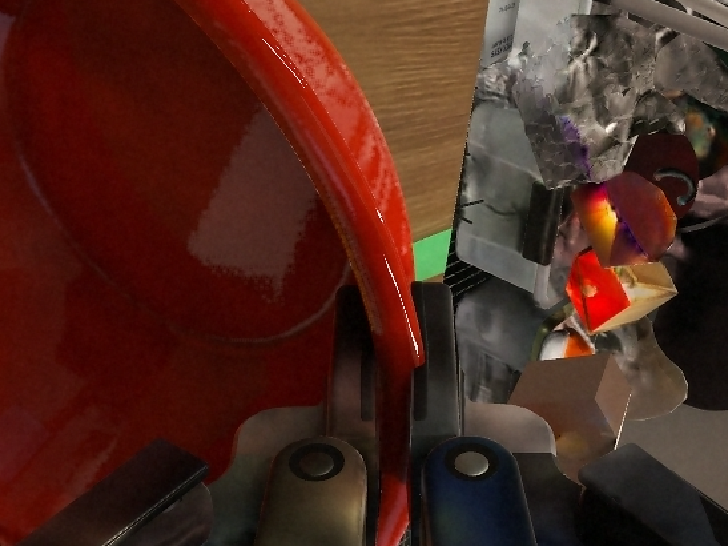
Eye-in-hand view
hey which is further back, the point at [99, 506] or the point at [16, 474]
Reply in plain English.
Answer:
the point at [16, 474]
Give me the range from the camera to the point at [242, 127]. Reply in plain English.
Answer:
It's roughly 0.209 m from the lens.
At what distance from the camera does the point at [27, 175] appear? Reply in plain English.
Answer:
Around 0.248 m.
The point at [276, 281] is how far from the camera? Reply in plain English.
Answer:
That's 0.227 m.
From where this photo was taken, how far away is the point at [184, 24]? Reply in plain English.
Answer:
About 0.204 m from the camera.
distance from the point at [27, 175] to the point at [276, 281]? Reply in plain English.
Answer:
About 0.066 m apart.
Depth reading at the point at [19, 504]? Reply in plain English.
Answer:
The depth is 0.240 m.
